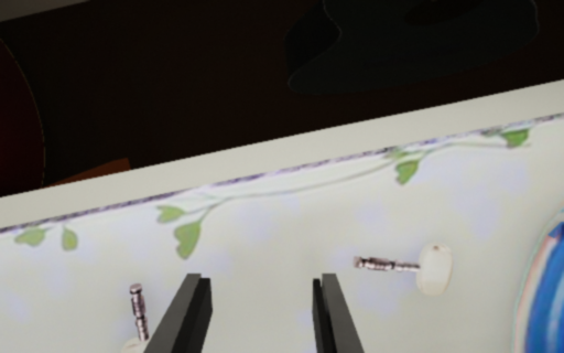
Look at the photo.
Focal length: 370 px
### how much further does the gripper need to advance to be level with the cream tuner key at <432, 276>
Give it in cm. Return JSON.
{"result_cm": 4.1}

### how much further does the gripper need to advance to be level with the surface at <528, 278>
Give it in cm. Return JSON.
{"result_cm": 4.5}

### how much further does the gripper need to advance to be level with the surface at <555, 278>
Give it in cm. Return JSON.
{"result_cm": 3.6}

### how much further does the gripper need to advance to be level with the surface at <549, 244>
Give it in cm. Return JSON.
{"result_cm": 4.3}

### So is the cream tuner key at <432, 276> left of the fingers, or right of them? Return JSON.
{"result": "right"}

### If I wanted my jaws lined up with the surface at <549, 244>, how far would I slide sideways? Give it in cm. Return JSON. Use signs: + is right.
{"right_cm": 11.8}

